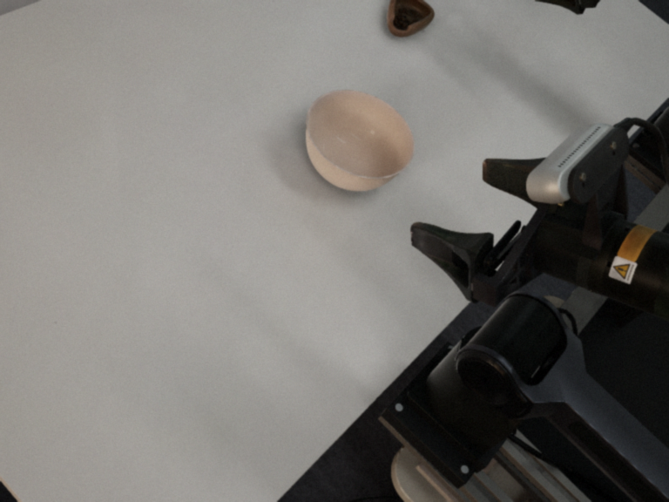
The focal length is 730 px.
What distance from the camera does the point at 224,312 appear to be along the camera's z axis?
32.66 inches

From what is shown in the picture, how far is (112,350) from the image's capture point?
30.27 inches

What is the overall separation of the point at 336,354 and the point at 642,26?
0.986 m

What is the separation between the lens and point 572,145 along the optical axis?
49.0 centimetres

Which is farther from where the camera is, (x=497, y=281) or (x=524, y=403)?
(x=524, y=403)

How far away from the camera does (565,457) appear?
2.694 feet

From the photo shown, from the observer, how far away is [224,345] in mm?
808

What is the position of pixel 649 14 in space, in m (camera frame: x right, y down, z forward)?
(0.621, -0.467, 1.436)

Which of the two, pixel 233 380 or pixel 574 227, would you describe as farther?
pixel 233 380

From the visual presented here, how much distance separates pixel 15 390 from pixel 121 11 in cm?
56.8

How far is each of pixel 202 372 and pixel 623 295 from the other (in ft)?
1.484

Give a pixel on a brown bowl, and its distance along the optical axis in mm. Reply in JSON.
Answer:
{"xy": [416, 6], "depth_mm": 1211}

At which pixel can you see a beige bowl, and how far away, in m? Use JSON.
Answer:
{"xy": [354, 151], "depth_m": 1.010}

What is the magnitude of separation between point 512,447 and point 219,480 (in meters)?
0.312

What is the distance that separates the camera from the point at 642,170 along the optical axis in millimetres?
1114

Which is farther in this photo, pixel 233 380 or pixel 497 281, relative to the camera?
pixel 233 380

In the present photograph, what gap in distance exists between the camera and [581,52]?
1.300 metres

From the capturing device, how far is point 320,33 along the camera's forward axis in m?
1.127

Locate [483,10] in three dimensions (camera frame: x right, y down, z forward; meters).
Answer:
(0.262, -0.425, 1.283)
